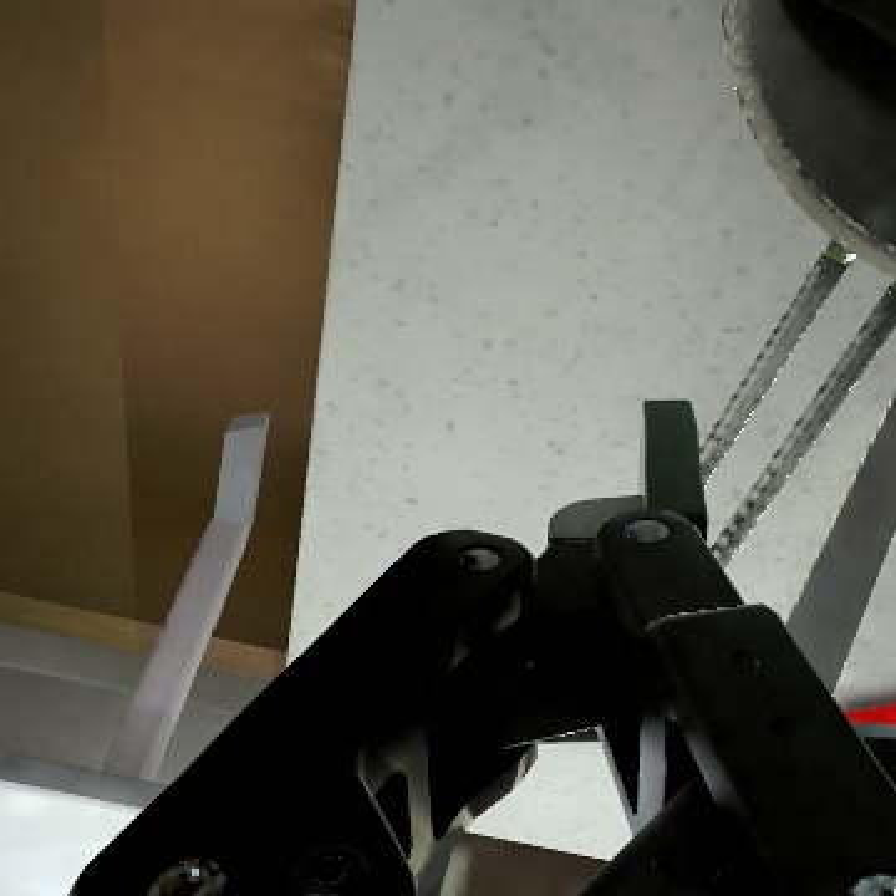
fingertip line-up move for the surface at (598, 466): 1 inch left and 6 inches down
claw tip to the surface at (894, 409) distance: 5 inches
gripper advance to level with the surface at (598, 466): 11 inches
